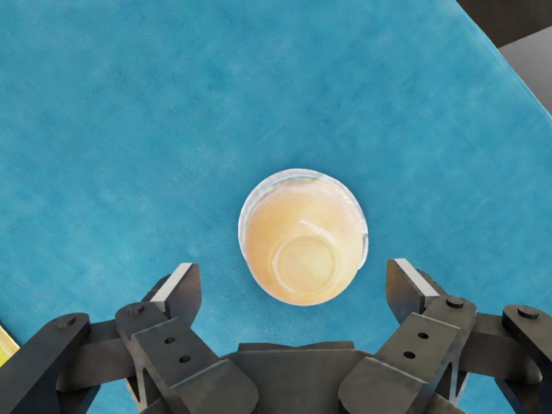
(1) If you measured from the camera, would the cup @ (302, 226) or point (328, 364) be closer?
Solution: point (328, 364)
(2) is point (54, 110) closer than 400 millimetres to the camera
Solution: Yes.
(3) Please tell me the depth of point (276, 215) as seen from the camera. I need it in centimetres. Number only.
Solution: 17.8
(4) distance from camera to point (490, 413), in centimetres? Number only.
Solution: 25.5
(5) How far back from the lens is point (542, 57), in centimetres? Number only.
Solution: 64.9
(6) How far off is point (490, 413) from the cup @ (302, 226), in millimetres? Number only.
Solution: 238
